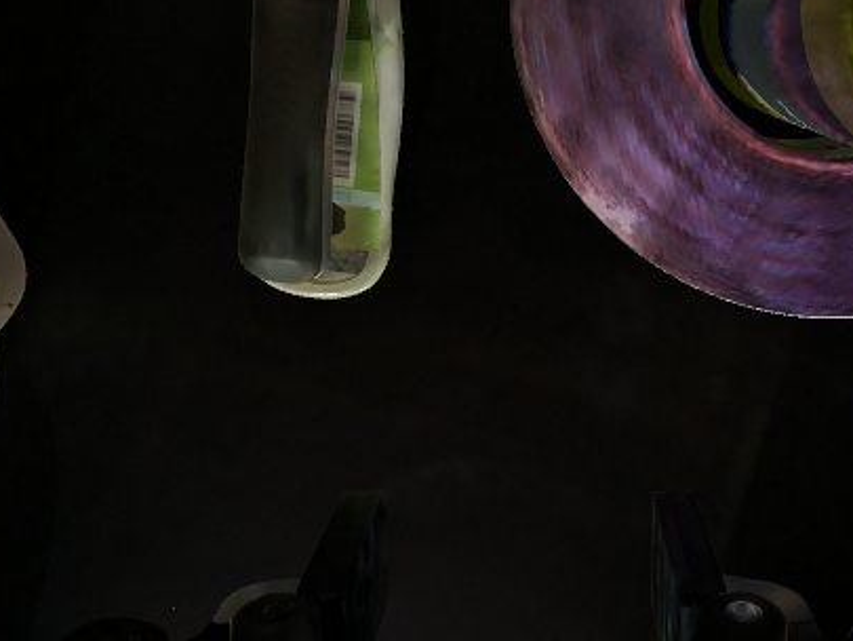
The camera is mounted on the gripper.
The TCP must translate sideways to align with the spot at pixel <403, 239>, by thirty-seven millimetres left.
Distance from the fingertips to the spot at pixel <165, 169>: one hundred fifty-eight millimetres.
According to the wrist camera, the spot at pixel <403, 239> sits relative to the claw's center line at thirty-six millimetres up.
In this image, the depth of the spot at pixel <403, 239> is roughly two hundred seventy-four millimetres.
